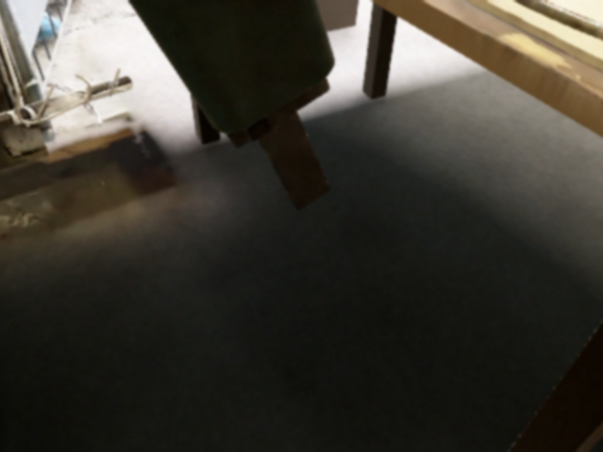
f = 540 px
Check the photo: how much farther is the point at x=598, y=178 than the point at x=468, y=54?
75.8 centimeters
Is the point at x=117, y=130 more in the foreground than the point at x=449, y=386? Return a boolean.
False
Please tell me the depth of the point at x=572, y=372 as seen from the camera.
45.1 centimeters
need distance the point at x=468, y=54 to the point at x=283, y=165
26.4 centimeters
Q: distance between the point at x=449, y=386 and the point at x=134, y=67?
114.6 centimeters
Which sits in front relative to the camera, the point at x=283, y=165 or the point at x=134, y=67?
The point at x=283, y=165
